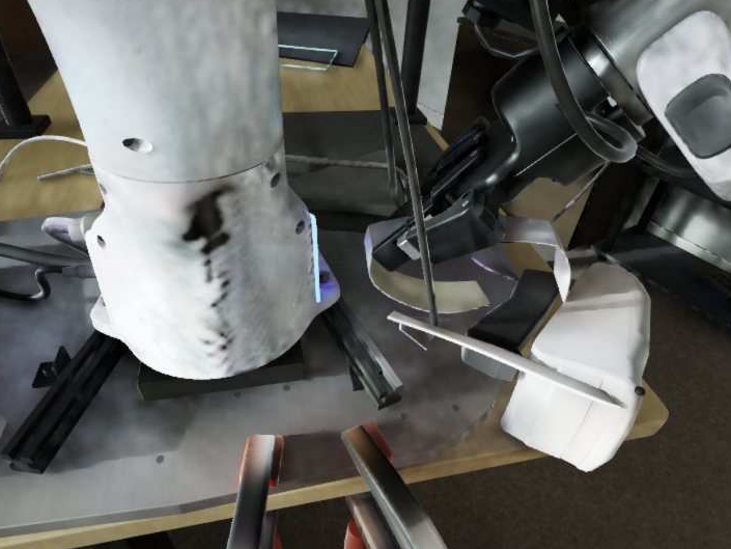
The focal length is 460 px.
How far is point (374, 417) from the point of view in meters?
0.333

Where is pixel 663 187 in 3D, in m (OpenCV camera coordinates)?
(1.127, -0.330, 1.756)

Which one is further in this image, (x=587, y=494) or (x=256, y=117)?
(x=587, y=494)

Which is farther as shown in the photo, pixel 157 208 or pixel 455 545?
pixel 455 545

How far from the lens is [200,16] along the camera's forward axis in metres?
0.192

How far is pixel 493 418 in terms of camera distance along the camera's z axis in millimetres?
355

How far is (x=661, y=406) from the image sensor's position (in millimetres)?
374

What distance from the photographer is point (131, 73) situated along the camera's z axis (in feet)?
0.648

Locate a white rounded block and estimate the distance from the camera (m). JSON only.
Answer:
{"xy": [601, 405], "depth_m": 0.286}

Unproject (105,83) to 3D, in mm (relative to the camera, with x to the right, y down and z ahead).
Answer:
(-115, -84, 202)

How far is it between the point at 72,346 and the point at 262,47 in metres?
0.289

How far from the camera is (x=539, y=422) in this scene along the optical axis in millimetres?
310

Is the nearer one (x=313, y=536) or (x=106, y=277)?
(x=106, y=277)

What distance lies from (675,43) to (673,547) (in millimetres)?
1185

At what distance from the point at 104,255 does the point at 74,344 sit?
128 mm

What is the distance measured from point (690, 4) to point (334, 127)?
615 mm

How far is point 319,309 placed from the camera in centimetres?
36.2

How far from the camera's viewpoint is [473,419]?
0.336m
